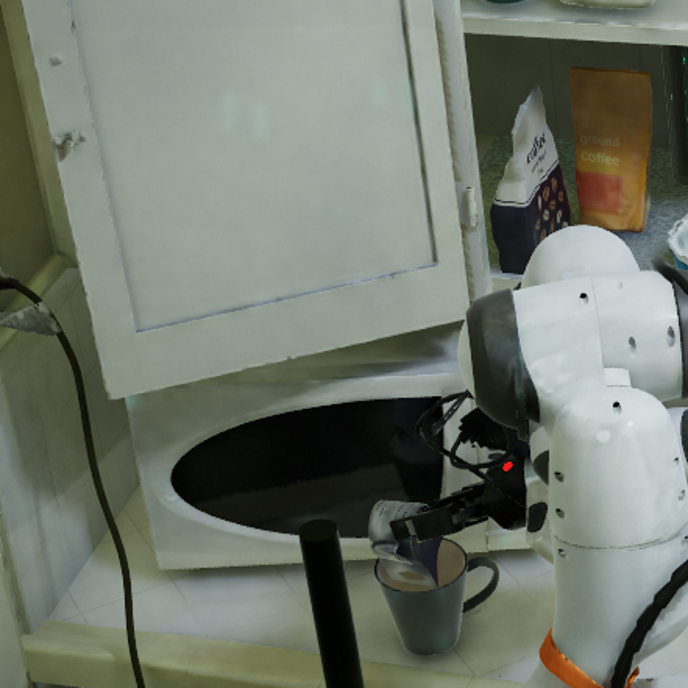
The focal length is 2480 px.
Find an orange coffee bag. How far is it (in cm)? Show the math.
Position in the image: (601, 139)
Edge pixels: (576, 150), (650, 150)
Apparent span = 650 - 576 = 74 px
Actual span: about 8.0 cm
Depth = focal length * actual span / apparent span = 2480 * 8.0 / 74 = 268.1 cm
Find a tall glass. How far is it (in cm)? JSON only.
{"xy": [685, 74], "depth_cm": 263.8}
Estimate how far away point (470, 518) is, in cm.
248.5
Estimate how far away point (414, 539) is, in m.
2.550
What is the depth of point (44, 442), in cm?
272.1
